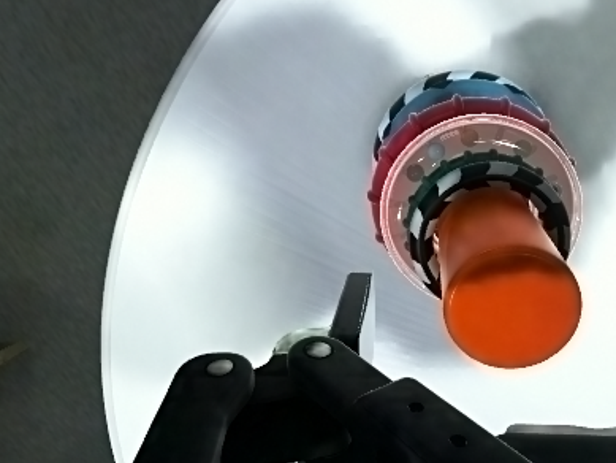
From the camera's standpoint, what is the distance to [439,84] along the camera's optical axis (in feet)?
0.929

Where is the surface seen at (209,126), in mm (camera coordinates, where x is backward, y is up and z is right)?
(-359, 65, -58)

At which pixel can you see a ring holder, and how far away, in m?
(520, 305), 0.159 m

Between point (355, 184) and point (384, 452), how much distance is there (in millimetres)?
270

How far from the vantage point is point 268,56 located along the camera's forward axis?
1.105ft

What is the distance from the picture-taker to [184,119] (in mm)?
360

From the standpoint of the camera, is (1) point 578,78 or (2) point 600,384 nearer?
(1) point 578,78

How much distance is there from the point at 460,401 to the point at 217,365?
32.4cm

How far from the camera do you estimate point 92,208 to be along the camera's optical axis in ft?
5.313

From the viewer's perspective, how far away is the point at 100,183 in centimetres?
158.8

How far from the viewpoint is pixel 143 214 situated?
388 mm

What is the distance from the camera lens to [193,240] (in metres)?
0.389

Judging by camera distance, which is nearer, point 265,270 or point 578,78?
point 578,78

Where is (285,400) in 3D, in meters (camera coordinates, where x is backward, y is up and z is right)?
(-0.113, -0.032, -0.004)

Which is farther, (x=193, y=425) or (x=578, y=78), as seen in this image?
(x=578, y=78)

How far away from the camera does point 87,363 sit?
1809mm

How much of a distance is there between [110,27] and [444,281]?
1.452m

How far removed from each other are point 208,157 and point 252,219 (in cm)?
4.8
